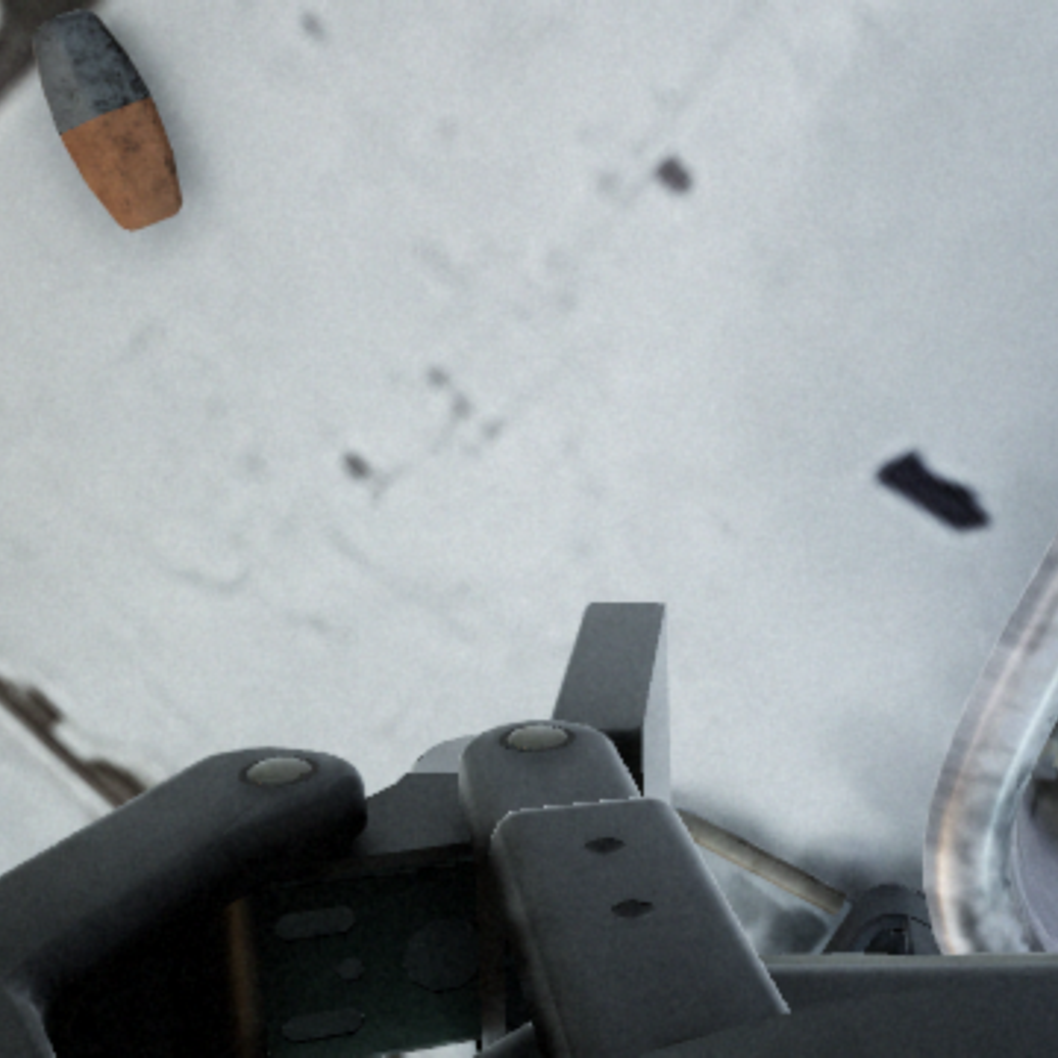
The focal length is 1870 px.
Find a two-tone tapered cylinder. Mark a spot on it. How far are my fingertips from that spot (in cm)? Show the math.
Where the fingertips would meet: pixel (871, 707), depth ≈ 19.0 cm
Two-tone tapered cylinder: pixel (104, 139), depth ≈ 29.0 cm
Ahead = object depth − fingertip depth = 29.0 − 19.0 = 10.0 cm
Right of the fingertips ≈ -11.4 cm
Down from the fingertips ≈ -7.9 cm
Straight-line distance = √(ahead² + right² + down²) = √(10.0² + (-11.4)² + (-7.9)²) = 17.1 cm
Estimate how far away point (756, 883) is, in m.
0.325
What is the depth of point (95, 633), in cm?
31.7
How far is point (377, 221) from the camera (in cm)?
30.1
